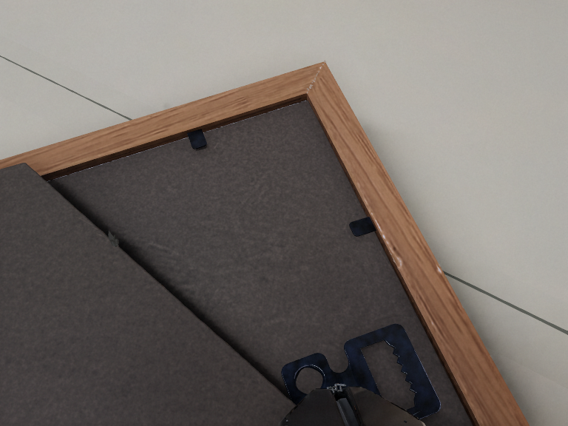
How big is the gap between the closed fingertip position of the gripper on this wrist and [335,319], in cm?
3.6

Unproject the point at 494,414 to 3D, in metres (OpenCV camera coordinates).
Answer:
(0.041, 0.040, 0.112)

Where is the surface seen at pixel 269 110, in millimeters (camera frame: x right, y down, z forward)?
(-4, -28, 155)

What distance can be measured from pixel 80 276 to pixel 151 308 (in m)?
0.02

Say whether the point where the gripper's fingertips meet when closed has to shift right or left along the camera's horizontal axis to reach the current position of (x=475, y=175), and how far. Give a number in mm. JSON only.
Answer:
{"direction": "right", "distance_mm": 50}

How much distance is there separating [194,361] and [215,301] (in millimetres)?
16

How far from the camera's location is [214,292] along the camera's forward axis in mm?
128

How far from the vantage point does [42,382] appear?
112mm

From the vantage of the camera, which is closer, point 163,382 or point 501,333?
point 163,382

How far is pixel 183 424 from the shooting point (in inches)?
4.27

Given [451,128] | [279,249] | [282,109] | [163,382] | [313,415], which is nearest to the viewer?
[313,415]

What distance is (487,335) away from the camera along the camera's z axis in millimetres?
149

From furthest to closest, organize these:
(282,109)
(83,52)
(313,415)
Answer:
(83,52)
(282,109)
(313,415)

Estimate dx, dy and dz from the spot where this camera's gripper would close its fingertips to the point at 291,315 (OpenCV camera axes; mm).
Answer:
(-6, -7, 37)

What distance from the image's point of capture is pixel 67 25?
0.21m

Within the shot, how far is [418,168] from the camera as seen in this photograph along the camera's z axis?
0.575 feet

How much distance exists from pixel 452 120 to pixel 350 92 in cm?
3.5

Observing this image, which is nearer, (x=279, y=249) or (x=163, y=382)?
(x=163, y=382)

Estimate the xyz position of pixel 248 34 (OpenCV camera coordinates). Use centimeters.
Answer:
(-1.3, -6.5, 20.7)

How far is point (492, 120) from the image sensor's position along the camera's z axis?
183 mm

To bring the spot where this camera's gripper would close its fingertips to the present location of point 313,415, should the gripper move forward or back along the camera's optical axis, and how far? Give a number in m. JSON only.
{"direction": "back", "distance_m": 0.019}

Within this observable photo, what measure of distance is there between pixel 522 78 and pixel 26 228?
0.16 m

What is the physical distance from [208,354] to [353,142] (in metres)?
0.07

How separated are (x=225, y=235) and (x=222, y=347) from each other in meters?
0.03

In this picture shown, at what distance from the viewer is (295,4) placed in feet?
0.70

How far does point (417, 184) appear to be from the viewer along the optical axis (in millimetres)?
172

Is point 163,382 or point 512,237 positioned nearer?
point 163,382
